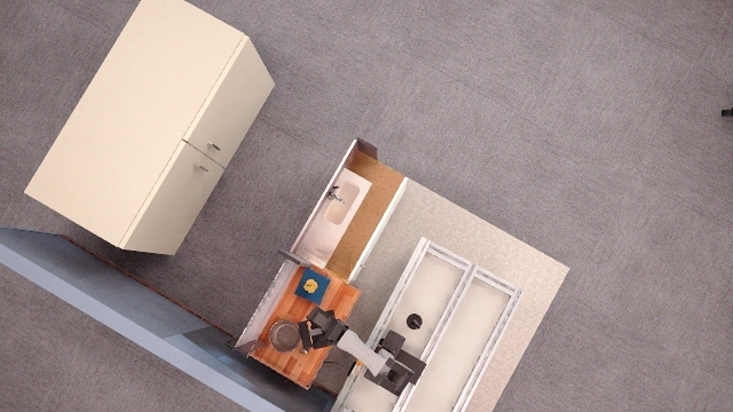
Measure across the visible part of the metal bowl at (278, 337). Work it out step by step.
Real span: about 11.9 cm
Edge pixels: (285, 319), (285, 352)
Span in the image = 352 - 319 = 33 px
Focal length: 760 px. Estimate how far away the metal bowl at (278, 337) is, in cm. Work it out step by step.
Depth = focal length * real span / span in the image = 760 * 11.9 / 33 = 274.1 cm
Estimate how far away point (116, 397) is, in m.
3.37
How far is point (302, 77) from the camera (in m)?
3.50
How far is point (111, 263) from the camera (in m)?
3.39
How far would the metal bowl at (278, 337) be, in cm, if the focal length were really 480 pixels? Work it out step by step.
Depth = focal length * real span / span in the image = 480 * 11.9 / 33 = 173.1 cm
